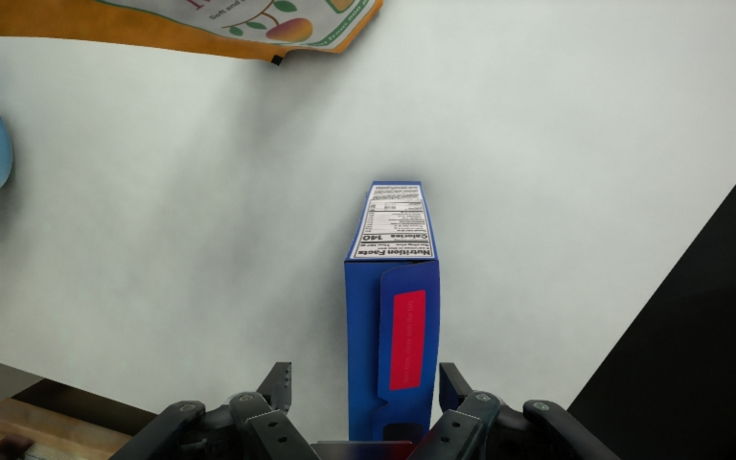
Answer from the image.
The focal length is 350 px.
In the camera on the hand, the point at (128, 253) is how much up or down from the gripper center line?
1: up: 2.2 inches 2: down: 2.2 inches
1: up: 2.2 inches

Would you say the point at (3, 121) is left or right of the gripper?
1: right 2: left
2: left

How far ahead of your fingertips is the point at (3, 121), counting only the way the gripper faces?
1: 7.8 inches 2: 4.4 inches
2: 4.4 inches

The gripper should point straight at the point at (458, 74). How far must it move in each in-plane direction?
1: left: 2.5 inches, down: 7.3 inches 2: right: 2.5 inches, down: 7.3 inches 3: left: 2.5 inches, up: 7.3 inches 4: right: 2.5 inches, up: 7.3 inches
4: right: 2.5 inches, up: 7.3 inches

need to line the fingers up with the point at (128, 253), which way, left or right?
1: right 2: left
2: left

In the wrist cam view, is the point at (3, 121) up or down from where the gripper points, and by how much?
1: down: 6.7 inches 2: up: 6.7 inches
2: up: 6.7 inches

